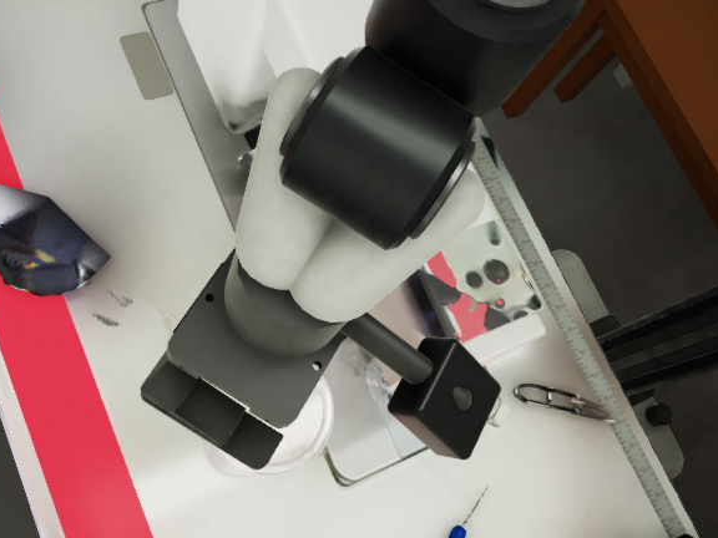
Prompt: Compare the depth of the thread snips at (547, 404) and the surface at (91, 471). Which is farther? Tell me briefly.
Response: I think the thread snips at (547, 404).

Prompt: Does the navy fabric scrap at (52, 250) or the surface at (191, 39) sit farther from the camera? Tell me briefly.
Response: The surface at (191, 39), it's more distant.

Prompt: How far away does the surface at (116, 255) sit from the point where this was shot? Give it in inches. Round it. Tell me briefly.
Response: The depth is 27 inches.

Prompt: If I'm looking through this camera, how far away is the surface at (14, 165)? Give it in inches. Round it. Tell me briefly.
Response: Maybe 27 inches.

Prompt: Which one is more distant from the lens: the surface at (81, 84) or the surface at (39, 506)? Tell me briefly.
Response: I think the surface at (81, 84).

Prompt: Give me the range from the camera to the surface at (441, 265). Give it in inches. Round it. Tell me briefly.
Response: Close to 20 inches.

Prompt: Estimate the real-world distance between the surface at (191, 39) and the navy fabric scrap at (52, 250). Give it in inches. Round it. Tell me briefly.
Response: Estimated: 10 inches.

Prompt: How distant is the thread snips at (547, 404) from the surface at (39, 506)? Give it in inches. Round it. Tell me briefly.
Response: It comes to 18 inches.

